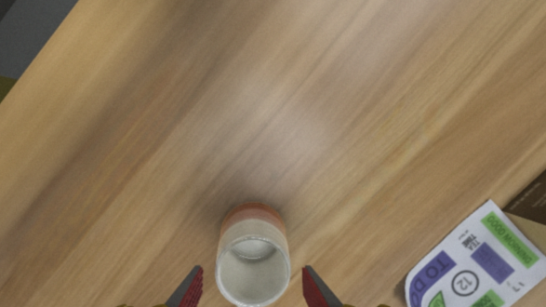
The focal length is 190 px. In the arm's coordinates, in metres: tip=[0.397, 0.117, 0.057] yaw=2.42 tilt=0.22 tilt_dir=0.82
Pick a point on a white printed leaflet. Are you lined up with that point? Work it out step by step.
White printed leaflet: at (502, 260)
Going straight down, the gripper lands at: (252, 229)
Error right in the picture ≈ 0.339 m
Error up in the picture ≈ -0.044 m
Picture right, in the arm's axes = (cos(yaw), sin(yaw)) = (cos(2.42), sin(2.42)) = (-0.751, 0.661)
Picture up, in the arm's axes = (-sin(yaw), cos(yaw)) = (-0.661, -0.751)
Move = error right × picture right + error up × picture up = 0.339 × (-0.751, 0.661) + (-0.044) × (-0.661, -0.751) = (-0.226, 0.257) m
New position = tip + move = (0.397, 0.117) + (-0.226, 0.257) = (0.171, 0.374) m
Length of the move = √((-0.226)² + 0.257²) = 0.342 m
Lined up (within 0.02 m)? 0.342 ≥ 0.02, so no
